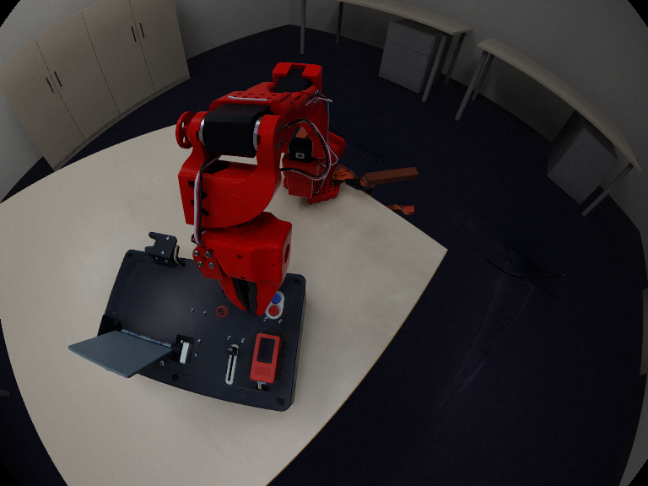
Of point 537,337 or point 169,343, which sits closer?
point 169,343

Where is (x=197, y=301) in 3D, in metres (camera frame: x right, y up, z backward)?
(-0.146, -0.067, -0.280)

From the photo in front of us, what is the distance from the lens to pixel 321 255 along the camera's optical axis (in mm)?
410

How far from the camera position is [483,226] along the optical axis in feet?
4.56

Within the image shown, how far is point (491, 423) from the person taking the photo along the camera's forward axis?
0.85m

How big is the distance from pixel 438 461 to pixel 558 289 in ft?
4.07

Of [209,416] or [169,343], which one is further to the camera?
[209,416]

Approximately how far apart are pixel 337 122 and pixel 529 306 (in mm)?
1700

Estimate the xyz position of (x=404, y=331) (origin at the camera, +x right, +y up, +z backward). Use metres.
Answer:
(0.345, -0.378, -1.073)

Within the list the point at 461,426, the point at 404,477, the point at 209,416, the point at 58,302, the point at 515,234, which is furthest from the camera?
the point at 515,234

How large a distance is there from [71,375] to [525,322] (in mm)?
1719

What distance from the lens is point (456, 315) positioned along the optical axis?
3.664 feet

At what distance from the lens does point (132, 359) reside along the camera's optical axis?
0.19 metres

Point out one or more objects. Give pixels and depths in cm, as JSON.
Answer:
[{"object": "black task board box", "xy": [234, 347], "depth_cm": 25.0}]

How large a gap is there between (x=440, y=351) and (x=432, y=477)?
1.883 feet

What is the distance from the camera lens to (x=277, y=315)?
27.9 cm

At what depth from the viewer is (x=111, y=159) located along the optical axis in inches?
19.84

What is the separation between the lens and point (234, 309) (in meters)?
0.28
